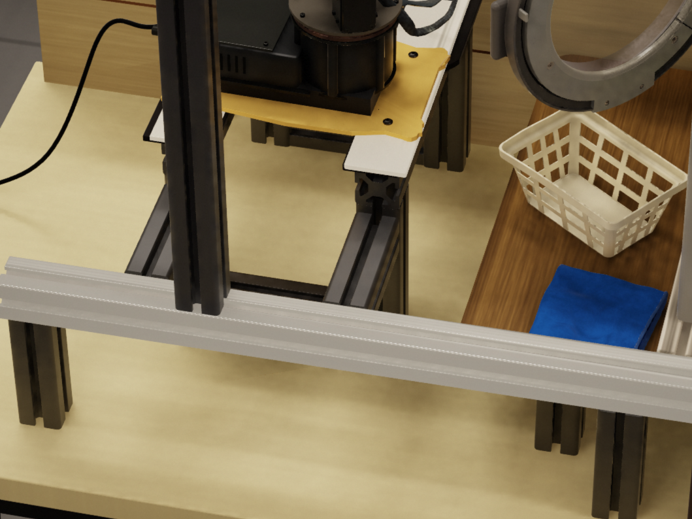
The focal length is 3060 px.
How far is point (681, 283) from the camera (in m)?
2.550
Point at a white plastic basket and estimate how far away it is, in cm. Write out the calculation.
Location: (608, 221)
Opposite edges: (523, 129), (656, 223)
Span in pixels = √((656 − 523)² + (223 − 129)²) = 163 px
Real span ≈ 14.7 cm
Depth = focal length × real span / span in pixels = 3060 × 14.7 / 163 = 276.0 cm
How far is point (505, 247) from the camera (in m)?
2.707
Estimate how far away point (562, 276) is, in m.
2.654
